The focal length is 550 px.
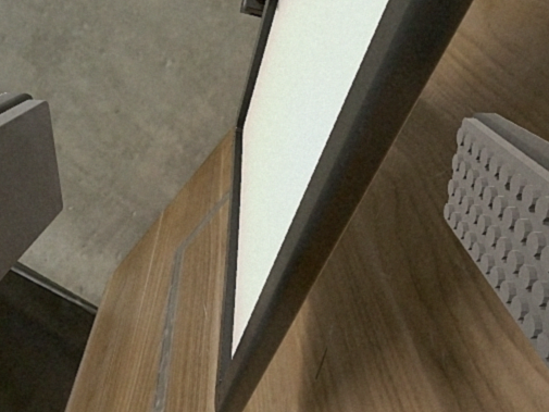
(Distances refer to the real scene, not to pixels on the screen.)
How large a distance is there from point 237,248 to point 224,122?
605mm

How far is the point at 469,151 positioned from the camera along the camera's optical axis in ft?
0.30

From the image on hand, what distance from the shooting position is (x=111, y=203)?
953 millimetres

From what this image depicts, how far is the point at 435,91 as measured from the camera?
1.362 feet

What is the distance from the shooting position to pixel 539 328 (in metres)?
0.07

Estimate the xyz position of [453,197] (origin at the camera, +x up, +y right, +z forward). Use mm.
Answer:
(2, 34, 100)

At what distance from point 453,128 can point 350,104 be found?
0.861 ft

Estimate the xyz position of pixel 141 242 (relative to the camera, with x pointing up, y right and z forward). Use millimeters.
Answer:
(-64, -224, 951)

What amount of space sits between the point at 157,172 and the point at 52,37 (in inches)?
9.80

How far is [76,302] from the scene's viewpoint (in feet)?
3.08

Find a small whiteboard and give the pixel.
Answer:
(315, 123)

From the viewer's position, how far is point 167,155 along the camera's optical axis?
36.12 inches

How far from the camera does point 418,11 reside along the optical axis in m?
0.10

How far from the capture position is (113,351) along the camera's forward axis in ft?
2.36

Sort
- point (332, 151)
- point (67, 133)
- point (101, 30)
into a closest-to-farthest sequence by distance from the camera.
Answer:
point (332, 151), point (101, 30), point (67, 133)

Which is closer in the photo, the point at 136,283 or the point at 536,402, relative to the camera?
the point at 536,402

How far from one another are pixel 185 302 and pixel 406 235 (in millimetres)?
329
